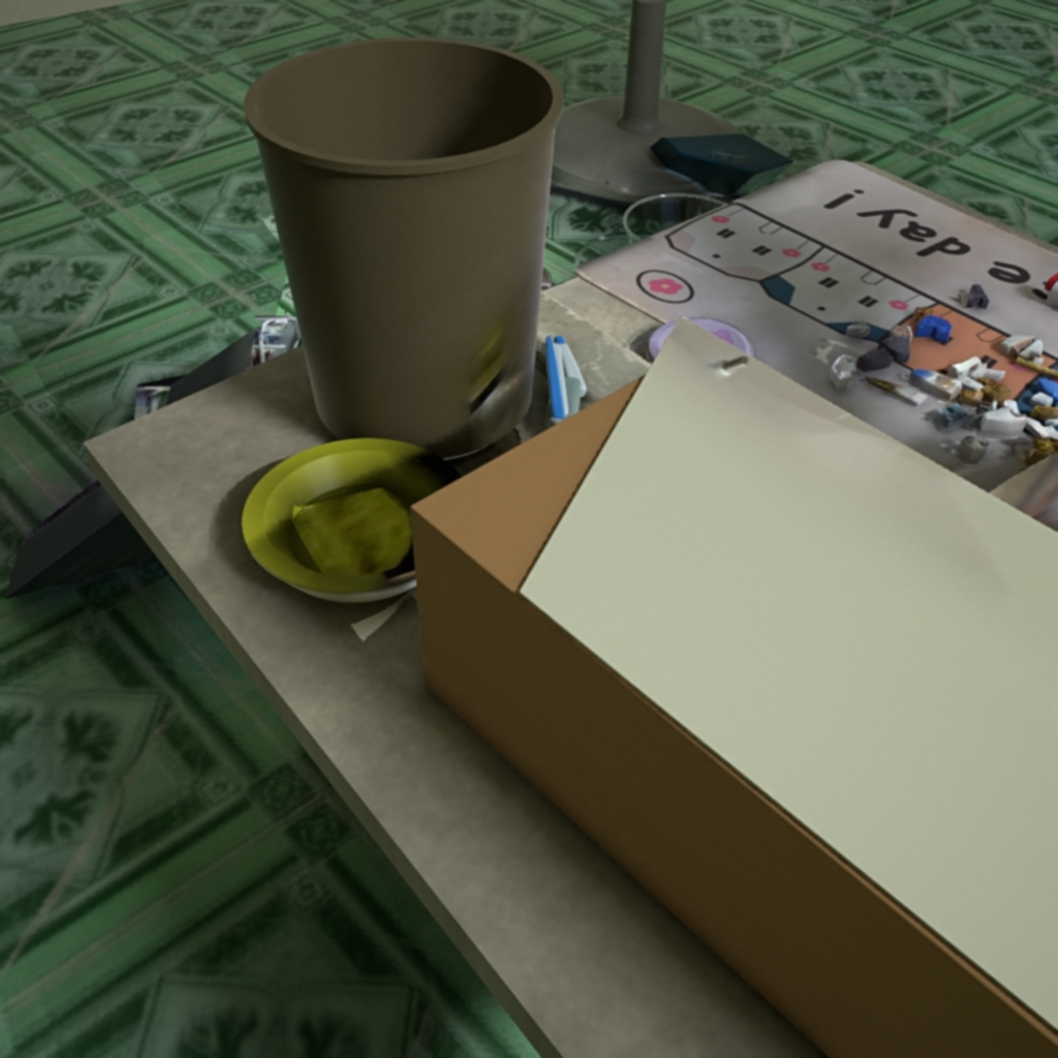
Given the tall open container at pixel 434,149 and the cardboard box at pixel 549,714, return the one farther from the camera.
the tall open container

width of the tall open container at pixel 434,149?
12.8 centimetres

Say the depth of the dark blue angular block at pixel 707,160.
129.5 centimetres

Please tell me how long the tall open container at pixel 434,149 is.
20.6 centimetres

